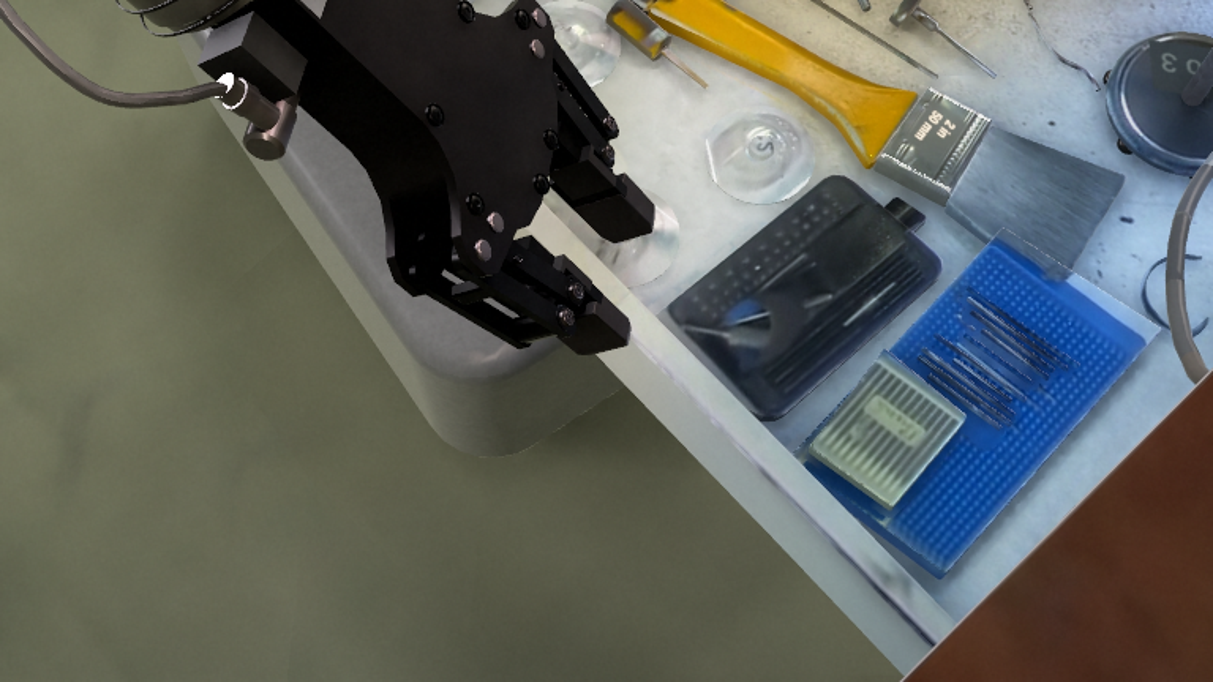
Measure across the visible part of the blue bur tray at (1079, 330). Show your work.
Real size: about 7.8 cm
Opposite edges: (905, 332), (1048, 458)
Size in the image = sqrt((1048 - 905)^2 + (458 - 332)^2) = 191 px
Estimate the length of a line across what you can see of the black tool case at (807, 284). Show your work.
Real size: about 6.8 cm
Opposite edges: (759, 230), (862, 346)
Size in the image = sqrt((862 - 759)^2 + (346 - 230)^2) = 155 px
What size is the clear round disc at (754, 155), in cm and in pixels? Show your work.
Real size: about 4.9 cm
Opposite edges: (704, 155), (814, 155)
Size in the image = 814 - 704 = 110 px
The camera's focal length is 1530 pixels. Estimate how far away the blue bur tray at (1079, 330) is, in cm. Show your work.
Depth = focal length * real size / size in the image = 1530 * 7.8 / 191 = 62.5 cm
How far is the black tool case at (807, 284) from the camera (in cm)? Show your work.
Depth = focal length * real size / size in the image = 1530 * 6.8 / 155 = 67.1 cm
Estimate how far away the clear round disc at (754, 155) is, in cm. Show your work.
Depth = focal length * real size / size in the image = 1530 * 4.9 / 110 = 68.2 cm
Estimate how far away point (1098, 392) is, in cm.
63.3
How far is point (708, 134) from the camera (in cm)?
69.3
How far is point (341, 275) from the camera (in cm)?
120.7
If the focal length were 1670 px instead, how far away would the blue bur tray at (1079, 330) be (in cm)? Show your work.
Depth = focal length * real size / size in the image = 1670 * 7.8 / 191 = 68.2 cm
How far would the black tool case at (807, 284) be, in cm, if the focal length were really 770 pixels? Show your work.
Depth = focal length * real size / size in the image = 770 * 6.8 / 155 = 33.8 cm
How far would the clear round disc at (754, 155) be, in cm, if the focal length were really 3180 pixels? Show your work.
Depth = focal length * real size / size in the image = 3180 * 4.9 / 110 = 141.7 cm
